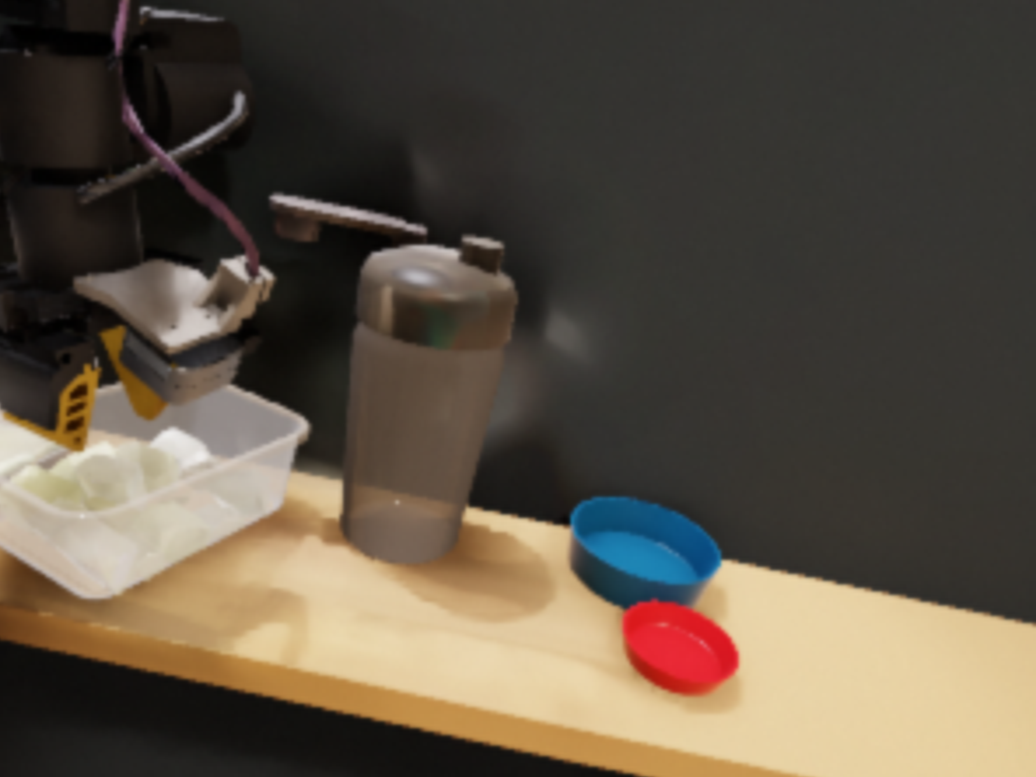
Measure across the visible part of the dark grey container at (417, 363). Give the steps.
Actual span ≈ 20.3 cm
Edge pixels: (384, 217), (457, 541)
Span in the image = √((457 − 384)² + (541 − 217)²) = 332 px
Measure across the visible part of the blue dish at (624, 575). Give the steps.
Actual span ≈ 10.7 cm
Edge pixels: (567, 553), (721, 553)
Span in the image = 721 − 567 = 154 px
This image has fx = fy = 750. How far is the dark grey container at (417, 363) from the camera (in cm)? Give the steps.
Depth = focal length × actual span ÷ span in the image = 750 × 20.3 ÷ 332 = 45.9 cm
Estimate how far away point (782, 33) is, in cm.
43.8
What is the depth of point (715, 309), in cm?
49.5
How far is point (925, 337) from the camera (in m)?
0.490
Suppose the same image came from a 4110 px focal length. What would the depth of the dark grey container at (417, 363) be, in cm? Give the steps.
Depth = focal length × actual span ÷ span in the image = 4110 × 20.3 ÷ 332 = 251.3 cm
